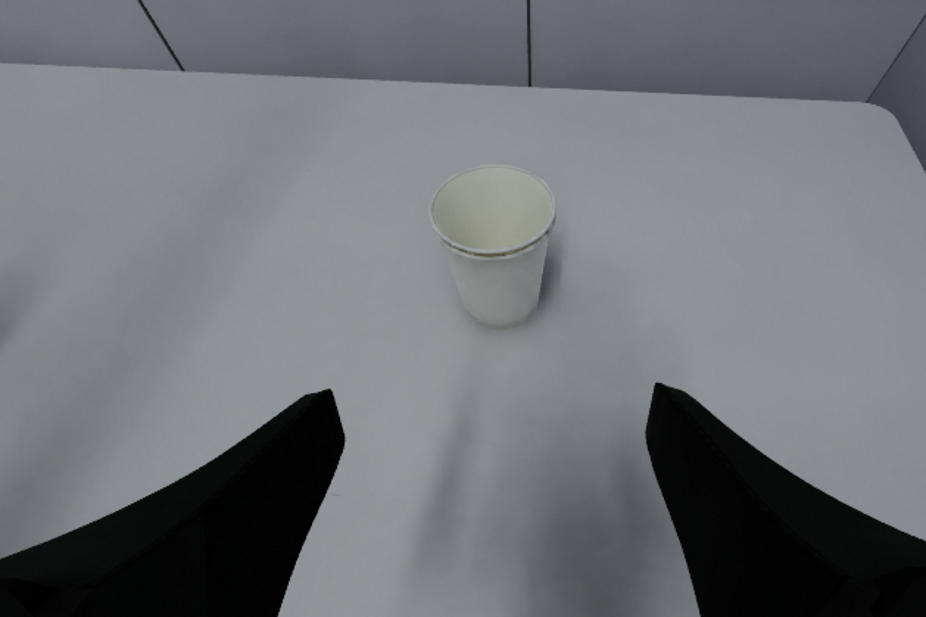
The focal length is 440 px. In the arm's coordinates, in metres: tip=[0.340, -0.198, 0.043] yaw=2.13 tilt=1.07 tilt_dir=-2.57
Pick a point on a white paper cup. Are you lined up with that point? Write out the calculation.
White paper cup: at (518, 215)
Where the gripper would land, going straight down: (512, 511)
Gap right in the picture ≈ 0.005 m
Gap up in the picture ≈ 0.177 m
Picture right, in the arm's axes = (cos(yaw), sin(yaw)) = (cos(2.13), sin(2.13)) = (-0.531, 0.848)
Picture up, in the arm's axes = (-sin(yaw), cos(yaw)) = (-0.848, -0.531)
Move = gap right × picture right + gap up × picture up = 0.005 × (-0.531, 0.848) + 0.177 × (-0.848, -0.531) = (-0.153, -0.090) m
Goal = tip + move = (0.340, -0.198) + (-0.153, -0.090) = (0.187, -0.288) m
Length of the move = √((-0.153)² + (-0.090)²) = 0.178 m
Lined up (within 0.02 m)? 0.178 ≥ 0.02, so no
